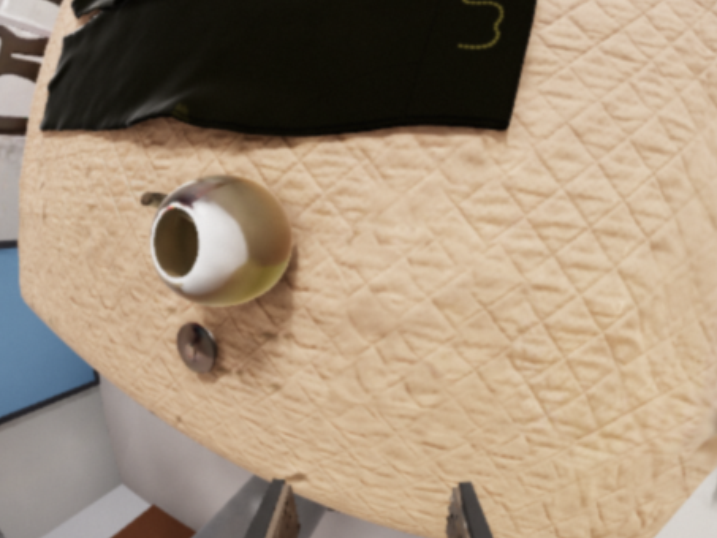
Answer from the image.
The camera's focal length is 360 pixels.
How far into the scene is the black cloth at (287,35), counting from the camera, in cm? 22.8 centimetres
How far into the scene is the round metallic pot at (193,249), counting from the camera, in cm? 24.4 centimetres
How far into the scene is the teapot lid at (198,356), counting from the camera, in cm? 27.0 centimetres
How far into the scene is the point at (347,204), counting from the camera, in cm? 23.3 centimetres
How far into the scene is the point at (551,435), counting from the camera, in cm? 19.9 centimetres
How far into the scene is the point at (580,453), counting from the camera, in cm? 18.6 centimetres
